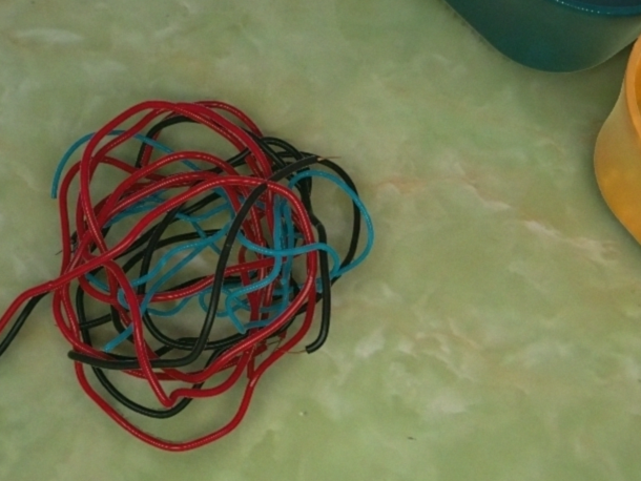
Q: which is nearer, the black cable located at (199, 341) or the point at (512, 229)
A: the black cable located at (199, 341)
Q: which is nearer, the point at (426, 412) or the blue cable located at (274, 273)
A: the blue cable located at (274, 273)
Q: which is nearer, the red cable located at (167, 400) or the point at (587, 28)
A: the red cable located at (167, 400)
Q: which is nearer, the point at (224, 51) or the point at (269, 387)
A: the point at (269, 387)
